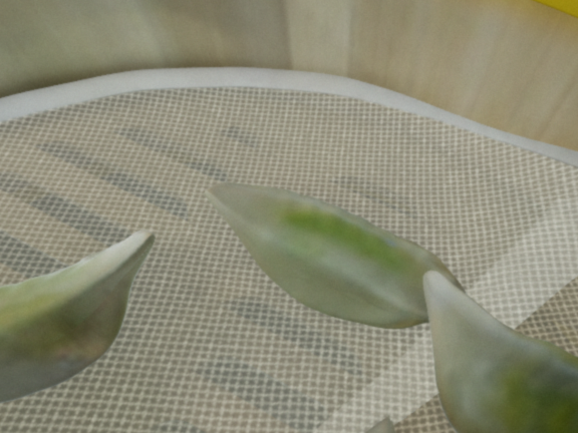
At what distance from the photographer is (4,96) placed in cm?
12.0

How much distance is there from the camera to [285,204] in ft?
0.243

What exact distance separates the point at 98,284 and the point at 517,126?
0.093 meters

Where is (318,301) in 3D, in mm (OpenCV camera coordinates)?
(7, 18, 72)

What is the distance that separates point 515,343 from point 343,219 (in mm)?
41

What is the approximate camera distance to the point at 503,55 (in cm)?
7.7

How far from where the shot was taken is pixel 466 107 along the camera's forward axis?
9.0 centimetres

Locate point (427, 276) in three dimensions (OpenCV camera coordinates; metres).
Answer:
(0.025, 0.011, 0.059)

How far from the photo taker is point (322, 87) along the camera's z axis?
0.108 meters

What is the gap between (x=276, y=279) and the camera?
7.3 cm

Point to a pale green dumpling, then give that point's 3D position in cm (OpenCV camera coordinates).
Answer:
[75, 318], at (-3.3, 1.8, 6.7)

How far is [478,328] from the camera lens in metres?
0.052

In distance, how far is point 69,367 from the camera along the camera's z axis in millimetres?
72
